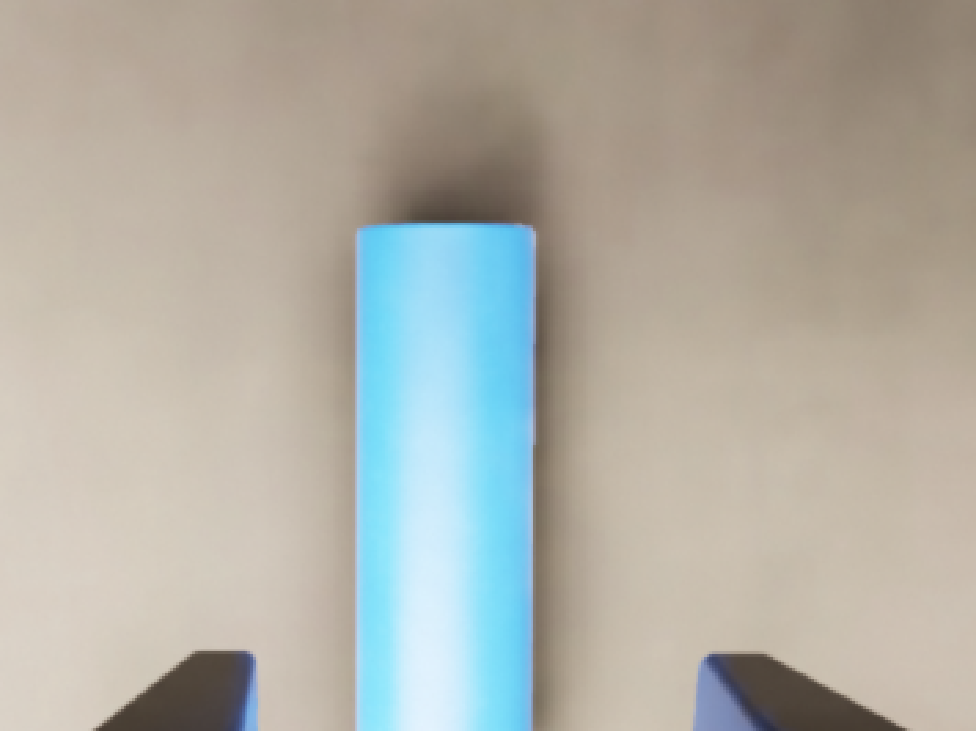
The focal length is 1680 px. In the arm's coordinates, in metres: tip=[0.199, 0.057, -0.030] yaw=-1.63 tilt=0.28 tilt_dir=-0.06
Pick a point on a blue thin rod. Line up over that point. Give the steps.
Blue thin rod: pixel (446, 306)
Spot straight below the gripper: (447, 654)
Gap right in the picture ≈ 0.000 m
Gap up in the picture ≈ 0.028 m
Picture right, in the arm's axes = (cos(yaw), sin(yaw)) = (cos(-1.63), sin(-1.63)) = (-0.059, -0.998)
Picture up, in the arm's axes = (-sin(yaw), cos(yaw)) = (0.998, -0.059)
Move = gap right · picture right + gap up · picture up = 0.000 · (-0.059, -0.998) + 0.028 · (0.998, -0.059) = (0.028, -0.002) m
New position = tip + move = (0.199, 0.057) + (0.028, -0.002) = (0.227, 0.055) m
Length of the move = √(0.028² + (-0.002)²) = 0.028 m
Lined up already (within 0.02 m)? 0.028 ≥ 0.02, so no
